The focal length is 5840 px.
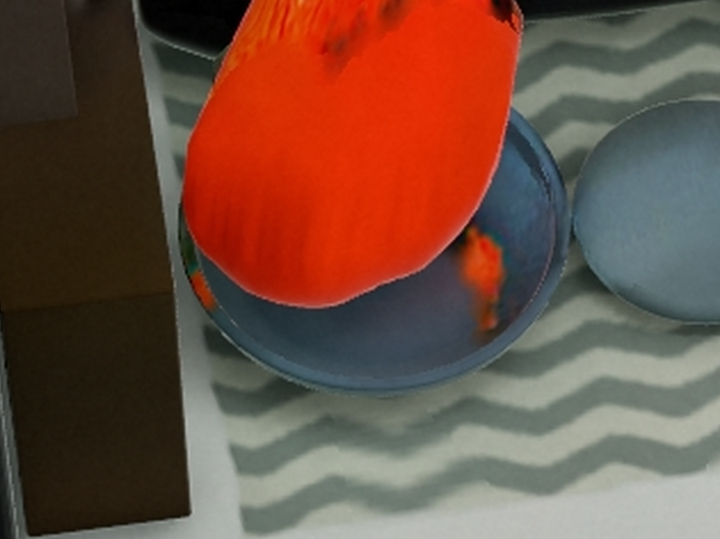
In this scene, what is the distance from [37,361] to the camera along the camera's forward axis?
1407 mm

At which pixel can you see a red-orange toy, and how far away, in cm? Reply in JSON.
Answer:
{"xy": [321, 92], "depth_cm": 146.2}

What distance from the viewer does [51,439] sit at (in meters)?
1.439

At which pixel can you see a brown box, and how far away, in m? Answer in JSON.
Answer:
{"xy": [94, 368], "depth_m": 1.413}

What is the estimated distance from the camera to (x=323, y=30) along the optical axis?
146.7 centimetres

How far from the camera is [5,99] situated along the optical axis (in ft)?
4.636

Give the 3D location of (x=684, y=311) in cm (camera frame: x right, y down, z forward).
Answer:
(8.4, 1.1, 150.4)

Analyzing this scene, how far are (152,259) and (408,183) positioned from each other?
0.315 ft

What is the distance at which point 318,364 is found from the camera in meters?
1.496

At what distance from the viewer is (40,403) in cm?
142.3

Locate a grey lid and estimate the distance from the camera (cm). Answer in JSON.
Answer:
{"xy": [666, 199], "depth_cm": 152.0}

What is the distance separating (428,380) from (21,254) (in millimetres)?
136

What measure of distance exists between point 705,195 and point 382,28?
10.8 centimetres

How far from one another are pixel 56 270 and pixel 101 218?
0.018 m

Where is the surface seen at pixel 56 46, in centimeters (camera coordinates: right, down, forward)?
(-7.3, -5.4, 141.2)

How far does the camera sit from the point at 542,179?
1519 millimetres

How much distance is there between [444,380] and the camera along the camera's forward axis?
1.484 meters
